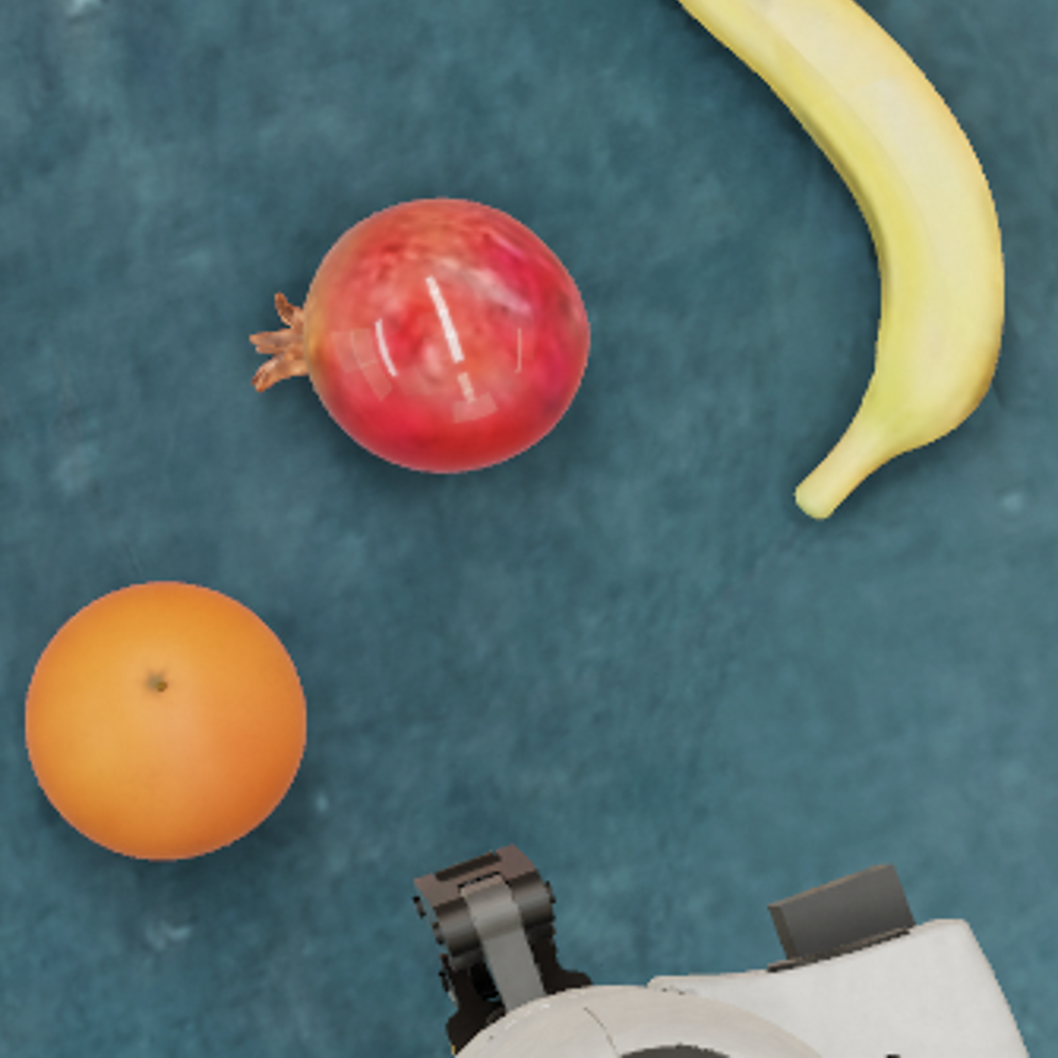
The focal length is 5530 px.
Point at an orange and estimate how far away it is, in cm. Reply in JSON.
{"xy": [210, 746], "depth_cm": 152.3}
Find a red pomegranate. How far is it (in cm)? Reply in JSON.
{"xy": [478, 371], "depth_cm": 153.8}
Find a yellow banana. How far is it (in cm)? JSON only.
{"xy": [825, 55], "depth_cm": 159.0}
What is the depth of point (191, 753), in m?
1.522
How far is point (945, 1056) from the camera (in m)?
1.105
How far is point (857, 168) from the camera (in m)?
1.598
